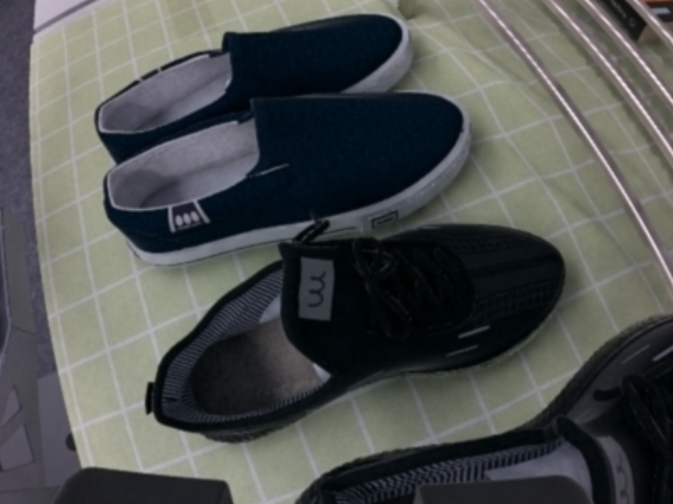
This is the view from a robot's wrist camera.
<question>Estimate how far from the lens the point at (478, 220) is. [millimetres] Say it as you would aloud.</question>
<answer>Three hundred forty-four millimetres</answer>
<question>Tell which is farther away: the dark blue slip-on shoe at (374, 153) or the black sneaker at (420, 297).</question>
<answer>The dark blue slip-on shoe</answer>
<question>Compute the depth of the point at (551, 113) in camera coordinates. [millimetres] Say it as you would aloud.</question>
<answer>Three hundred sixty-seven millimetres</answer>
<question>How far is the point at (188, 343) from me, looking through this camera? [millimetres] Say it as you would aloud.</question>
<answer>Two hundred forty millimetres</answer>
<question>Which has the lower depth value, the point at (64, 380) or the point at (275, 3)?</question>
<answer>The point at (64, 380)</answer>
